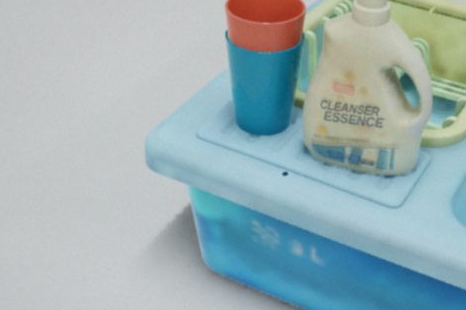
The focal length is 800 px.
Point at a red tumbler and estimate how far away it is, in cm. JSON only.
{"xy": [252, 13], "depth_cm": 42.3}
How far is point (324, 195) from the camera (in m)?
0.395
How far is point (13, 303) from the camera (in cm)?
45.7
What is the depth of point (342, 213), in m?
0.385
